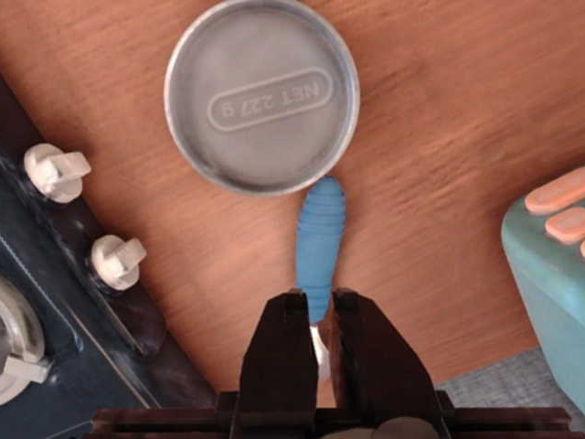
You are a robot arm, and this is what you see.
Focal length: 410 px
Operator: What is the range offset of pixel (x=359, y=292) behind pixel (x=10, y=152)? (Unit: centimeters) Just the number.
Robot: 6.6
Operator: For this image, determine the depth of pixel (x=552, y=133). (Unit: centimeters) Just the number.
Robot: 20.3
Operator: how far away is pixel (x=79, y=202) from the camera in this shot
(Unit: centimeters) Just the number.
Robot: 19.5
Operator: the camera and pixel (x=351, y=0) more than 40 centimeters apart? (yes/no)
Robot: No
